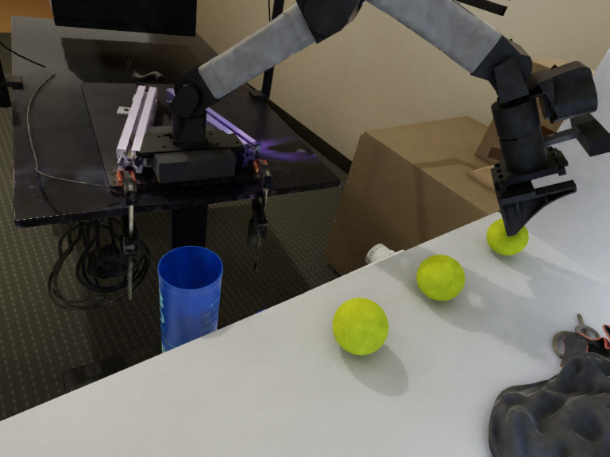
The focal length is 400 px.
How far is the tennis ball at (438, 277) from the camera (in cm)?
53.3
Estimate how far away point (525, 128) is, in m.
0.559
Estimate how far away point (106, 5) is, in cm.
103.1
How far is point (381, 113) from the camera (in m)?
2.136
